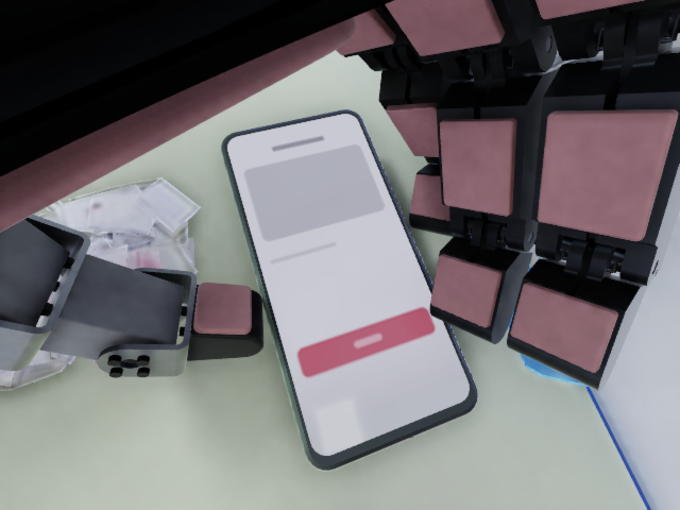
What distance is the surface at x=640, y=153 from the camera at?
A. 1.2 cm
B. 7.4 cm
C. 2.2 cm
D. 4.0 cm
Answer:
B
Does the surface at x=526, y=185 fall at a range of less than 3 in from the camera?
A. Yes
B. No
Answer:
B
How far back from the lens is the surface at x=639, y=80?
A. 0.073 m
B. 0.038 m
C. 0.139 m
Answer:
A
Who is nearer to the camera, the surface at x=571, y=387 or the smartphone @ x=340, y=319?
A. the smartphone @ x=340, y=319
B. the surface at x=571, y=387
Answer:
A
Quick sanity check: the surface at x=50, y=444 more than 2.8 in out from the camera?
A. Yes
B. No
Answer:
A
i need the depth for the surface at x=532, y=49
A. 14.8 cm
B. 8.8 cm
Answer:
B
